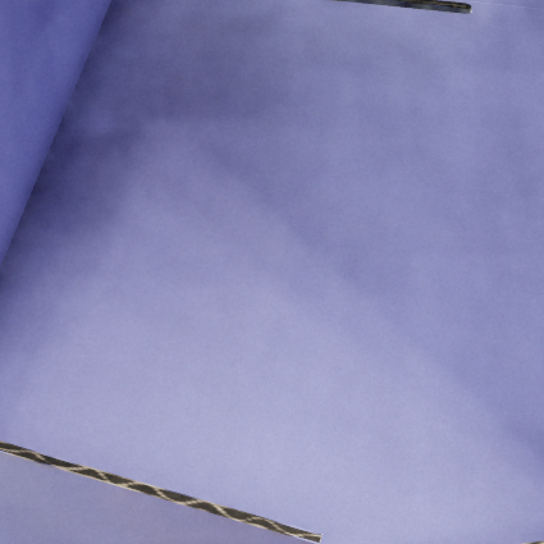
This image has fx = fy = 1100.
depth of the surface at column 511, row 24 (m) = 0.213
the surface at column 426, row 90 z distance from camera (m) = 0.193
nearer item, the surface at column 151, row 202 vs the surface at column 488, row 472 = surface at column 488, row 472
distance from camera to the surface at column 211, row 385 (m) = 0.139
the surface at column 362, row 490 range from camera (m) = 0.127
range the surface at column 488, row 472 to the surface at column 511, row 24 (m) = 0.112
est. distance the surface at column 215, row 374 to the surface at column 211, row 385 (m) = 0.002
